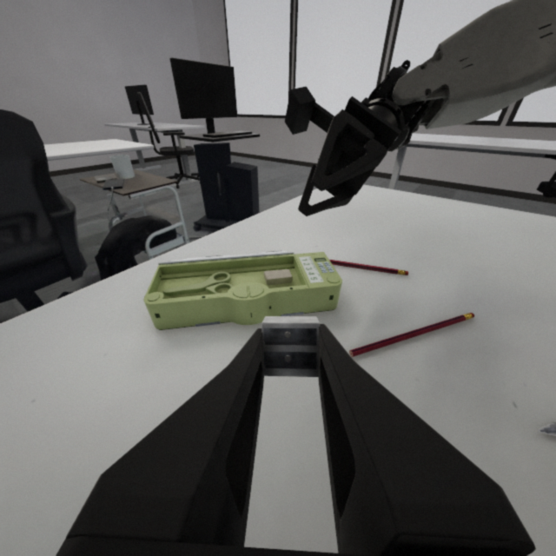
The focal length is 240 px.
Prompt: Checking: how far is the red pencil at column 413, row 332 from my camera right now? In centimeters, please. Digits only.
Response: 30.0

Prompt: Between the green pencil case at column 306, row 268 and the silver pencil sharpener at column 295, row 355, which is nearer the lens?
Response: silver pencil sharpener

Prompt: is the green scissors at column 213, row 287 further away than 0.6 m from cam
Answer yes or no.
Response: No.

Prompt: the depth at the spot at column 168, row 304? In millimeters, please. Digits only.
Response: 289

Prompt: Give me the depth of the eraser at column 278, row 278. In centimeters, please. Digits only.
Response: 33.8

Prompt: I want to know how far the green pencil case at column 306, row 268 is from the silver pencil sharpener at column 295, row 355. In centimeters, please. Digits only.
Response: 24.8

